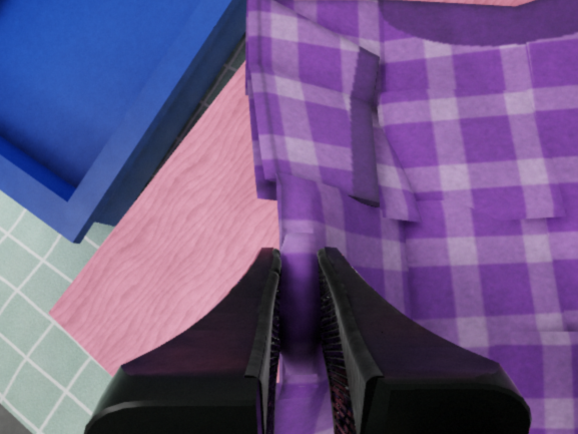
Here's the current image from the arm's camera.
Input: Depth-wise, the spot at pixel (510, 292) or the spot at pixel (92, 294): which comes first?
Output: the spot at pixel (510, 292)
Input: Identify the one closer to the camera: the spot at pixel (301, 147) or the spot at pixel (9, 229).
Output: the spot at pixel (301, 147)
Input: closest to cam between the spot at pixel (304, 105) and the spot at pixel (393, 344)?
Output: the spot at pixel (393, 344)
Input: Compute the norm of the vector from the spot at pixel (301, 147) to the spot at pixel (9, 229). Answer in mm.
Output: 324 mm
Input: Estimate the distance between the camera and the spot at pixel (568, 1). Answer in mm.
Output: 214 mm
